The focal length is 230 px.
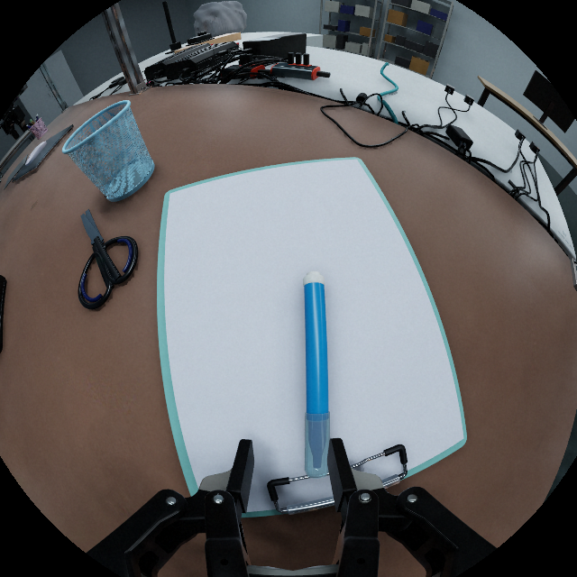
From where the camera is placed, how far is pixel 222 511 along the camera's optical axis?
0.05 meters

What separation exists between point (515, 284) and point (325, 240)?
0.24 meters

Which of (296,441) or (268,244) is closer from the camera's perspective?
(296,441)

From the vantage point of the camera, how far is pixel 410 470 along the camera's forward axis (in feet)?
0.39

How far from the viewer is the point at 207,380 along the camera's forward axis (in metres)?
0.14

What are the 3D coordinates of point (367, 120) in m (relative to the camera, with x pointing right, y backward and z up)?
(0.122, -0.274, 0.259)

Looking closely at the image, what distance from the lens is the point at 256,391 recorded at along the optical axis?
5.60 inches

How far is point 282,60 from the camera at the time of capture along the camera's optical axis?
0.37 m

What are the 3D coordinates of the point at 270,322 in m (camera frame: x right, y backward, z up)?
(-0.013, -0.160, -0.024)

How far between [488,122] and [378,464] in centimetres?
87.0

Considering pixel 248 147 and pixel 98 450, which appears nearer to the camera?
pixel 98 450

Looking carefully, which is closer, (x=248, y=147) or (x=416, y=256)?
(x=416, y=256)

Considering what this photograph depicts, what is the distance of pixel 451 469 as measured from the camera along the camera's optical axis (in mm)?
116

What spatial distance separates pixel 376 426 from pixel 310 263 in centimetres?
13.1

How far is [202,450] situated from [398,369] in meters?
0.15

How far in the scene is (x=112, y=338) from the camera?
160 mm

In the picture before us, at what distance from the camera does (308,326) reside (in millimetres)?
144
